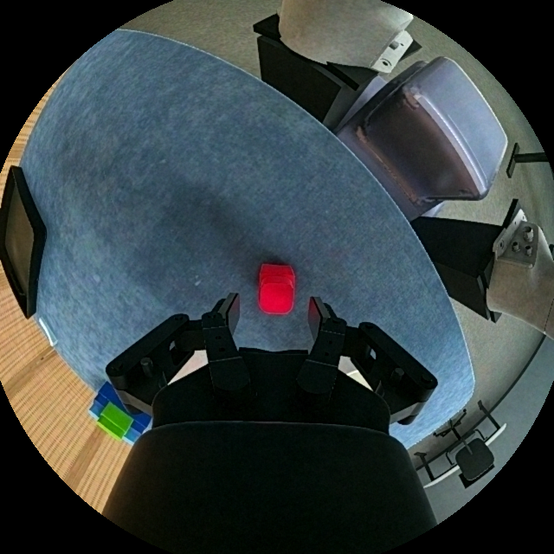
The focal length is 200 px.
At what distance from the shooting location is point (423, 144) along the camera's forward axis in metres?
0.195

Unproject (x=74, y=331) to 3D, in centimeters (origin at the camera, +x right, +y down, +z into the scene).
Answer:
(-41.4, 11.2, 25.6)

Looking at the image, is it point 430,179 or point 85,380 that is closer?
point 430,179

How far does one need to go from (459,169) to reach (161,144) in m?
0.388

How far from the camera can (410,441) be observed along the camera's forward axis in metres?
0.378

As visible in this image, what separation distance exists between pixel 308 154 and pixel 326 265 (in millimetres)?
123

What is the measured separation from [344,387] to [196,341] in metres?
0.081

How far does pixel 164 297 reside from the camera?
0.761 feet

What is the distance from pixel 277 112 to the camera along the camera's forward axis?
17.1 cm

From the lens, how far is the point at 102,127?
0.158m

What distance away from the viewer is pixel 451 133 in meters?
0.144

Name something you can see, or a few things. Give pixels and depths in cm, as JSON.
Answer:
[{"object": "green block", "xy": [110, 421], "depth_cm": 22.9}, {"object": "red block", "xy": [282, 287], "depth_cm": 16.9}]

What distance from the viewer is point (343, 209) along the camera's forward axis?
0.204m

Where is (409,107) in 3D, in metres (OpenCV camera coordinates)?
(0.169, -0.217, 0.157)

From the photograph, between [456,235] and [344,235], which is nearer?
[344,235]

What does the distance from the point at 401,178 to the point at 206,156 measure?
352 millimetres

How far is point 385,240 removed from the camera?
213mm

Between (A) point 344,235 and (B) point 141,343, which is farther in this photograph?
(A) point 344,235
